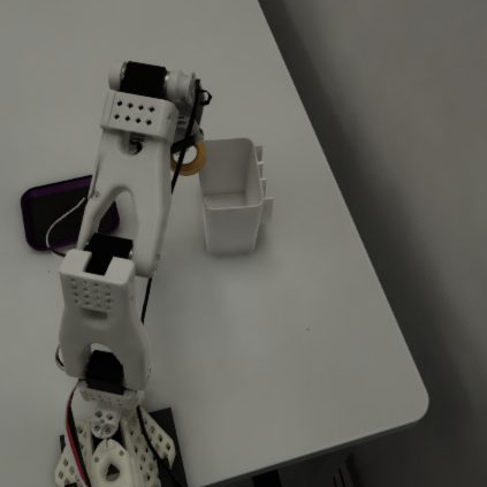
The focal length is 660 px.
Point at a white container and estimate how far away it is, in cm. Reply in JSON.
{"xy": [238, 187], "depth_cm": 79.1}
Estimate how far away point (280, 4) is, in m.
1.109
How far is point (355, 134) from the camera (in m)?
0.905
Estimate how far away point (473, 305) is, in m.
0.685
